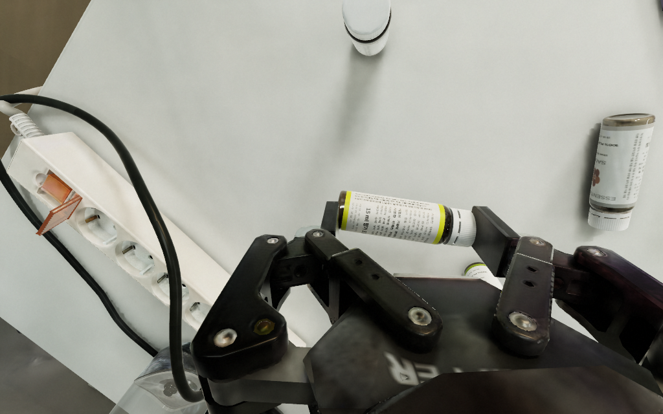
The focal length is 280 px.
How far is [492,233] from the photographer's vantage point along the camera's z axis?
0.13 m

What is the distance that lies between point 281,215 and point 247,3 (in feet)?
0.54

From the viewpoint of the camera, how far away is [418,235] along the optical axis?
15.3 centimetres

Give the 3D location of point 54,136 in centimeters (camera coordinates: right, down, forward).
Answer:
(-24.3, -6.2, 24.2)

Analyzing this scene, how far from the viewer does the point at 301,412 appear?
0.38 metres

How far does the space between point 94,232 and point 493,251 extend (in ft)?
1.07

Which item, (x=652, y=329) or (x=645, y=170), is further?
(x=645, y=170)

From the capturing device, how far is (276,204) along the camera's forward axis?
0.839ft

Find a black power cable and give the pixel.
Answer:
(177, 315)

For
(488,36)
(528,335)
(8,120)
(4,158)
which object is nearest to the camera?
(528,335)

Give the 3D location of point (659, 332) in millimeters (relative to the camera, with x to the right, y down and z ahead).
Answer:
(90, 34, 76)

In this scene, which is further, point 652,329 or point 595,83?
point 595,83

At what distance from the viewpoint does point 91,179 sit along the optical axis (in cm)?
24.4

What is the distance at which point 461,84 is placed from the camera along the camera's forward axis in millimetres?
195

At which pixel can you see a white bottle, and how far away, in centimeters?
(355,210), 15.2 centimeters

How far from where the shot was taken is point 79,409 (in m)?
0.80

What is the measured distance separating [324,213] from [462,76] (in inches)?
5.63

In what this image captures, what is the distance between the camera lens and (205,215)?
0.27 m

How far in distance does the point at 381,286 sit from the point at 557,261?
0.08 metres

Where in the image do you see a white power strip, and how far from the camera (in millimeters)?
[41,160], 226 millimeters
